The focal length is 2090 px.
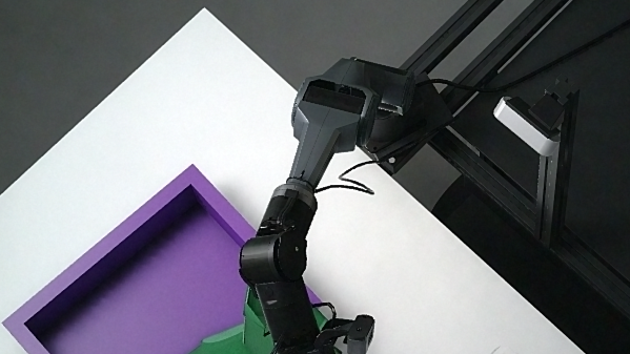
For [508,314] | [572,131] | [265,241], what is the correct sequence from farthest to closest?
[508,314] > [572,131] > [265,241]

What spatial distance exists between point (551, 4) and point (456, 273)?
444 mm

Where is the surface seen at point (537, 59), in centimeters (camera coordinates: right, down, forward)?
(33.1, -17.5, 309.7)

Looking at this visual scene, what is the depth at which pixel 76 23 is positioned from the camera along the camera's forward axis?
397.2 cm

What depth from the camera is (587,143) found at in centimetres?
304.5

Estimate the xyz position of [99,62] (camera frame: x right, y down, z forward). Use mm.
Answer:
(-405, -215, 3941)

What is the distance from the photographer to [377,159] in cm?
300.8

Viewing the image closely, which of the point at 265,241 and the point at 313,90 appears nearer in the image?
the point at 265,241

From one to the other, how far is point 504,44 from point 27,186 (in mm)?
730

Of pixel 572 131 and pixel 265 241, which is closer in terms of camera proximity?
pixel 265 241

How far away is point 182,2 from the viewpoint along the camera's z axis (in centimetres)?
397.1

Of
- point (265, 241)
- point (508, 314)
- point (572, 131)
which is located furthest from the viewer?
point (508, 314)

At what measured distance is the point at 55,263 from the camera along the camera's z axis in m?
3.012

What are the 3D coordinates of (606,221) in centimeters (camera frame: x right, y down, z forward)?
(42.1, 6.4, 300.2)

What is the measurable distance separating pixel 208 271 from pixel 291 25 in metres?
1.046

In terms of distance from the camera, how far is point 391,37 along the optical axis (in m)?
3.914

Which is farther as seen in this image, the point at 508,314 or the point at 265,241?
the point at 508,314

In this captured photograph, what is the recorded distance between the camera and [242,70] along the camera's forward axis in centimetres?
309.4

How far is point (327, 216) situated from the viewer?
3005 millimetres

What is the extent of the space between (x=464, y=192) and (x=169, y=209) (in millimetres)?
824

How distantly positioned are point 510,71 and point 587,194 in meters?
0.223

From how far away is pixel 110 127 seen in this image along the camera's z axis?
3079mm

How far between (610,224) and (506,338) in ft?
0.778
